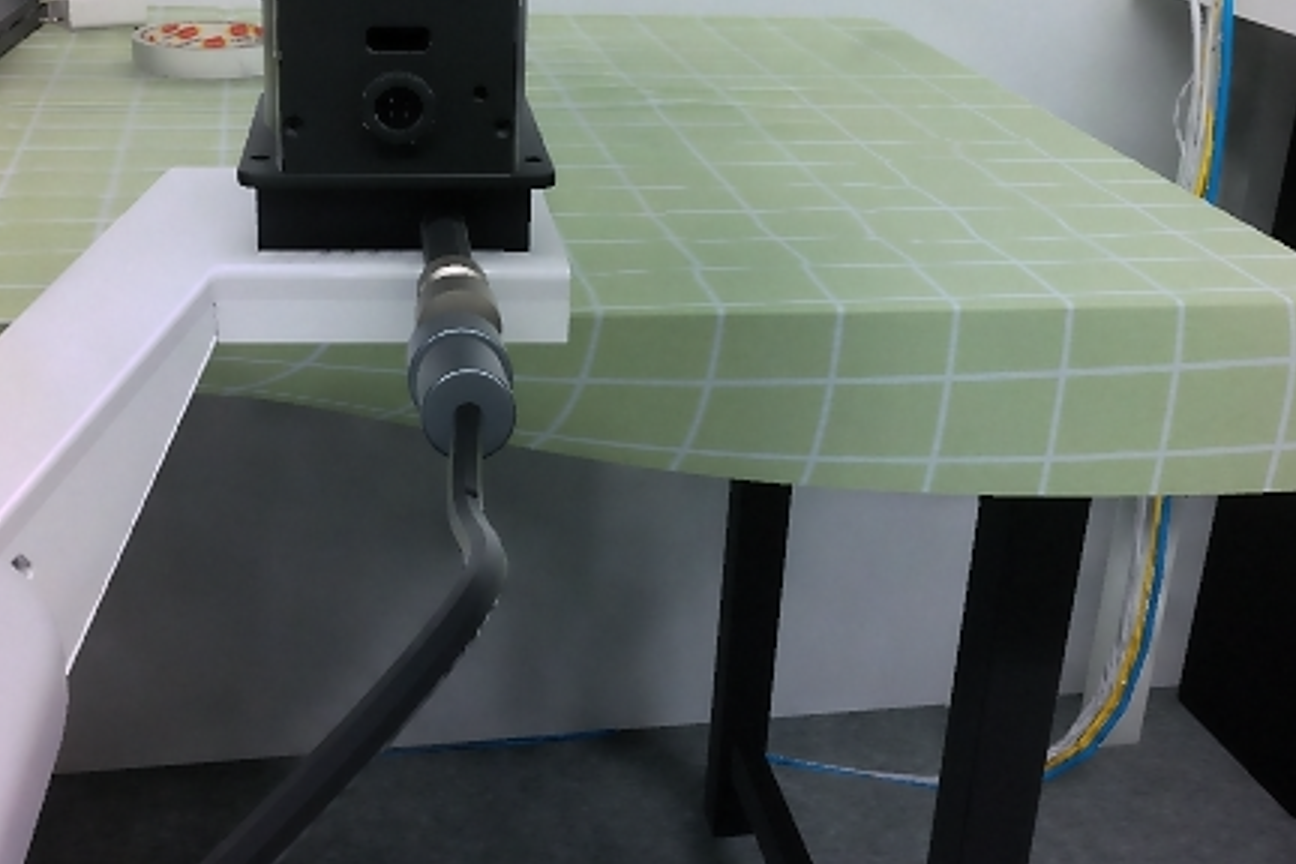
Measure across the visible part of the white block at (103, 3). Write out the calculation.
True size ≈ 6.3 cm
Endpoints: (48, 6), (146, 1)
Size in pixels = √((146 - 48)² + (6 - 1)²) = 98 px
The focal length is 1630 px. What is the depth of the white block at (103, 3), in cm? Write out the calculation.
Depth = focal length · true size / size in pixels = 1630 · 6.3 / 98 = 104.8 cm
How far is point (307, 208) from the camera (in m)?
0.42
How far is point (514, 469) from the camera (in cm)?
138.0
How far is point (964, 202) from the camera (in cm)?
77.3
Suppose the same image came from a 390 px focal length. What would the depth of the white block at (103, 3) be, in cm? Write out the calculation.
Depth = focal length · true size / size in pixels = 390 · 6.3 / 98 = 25.1 cm
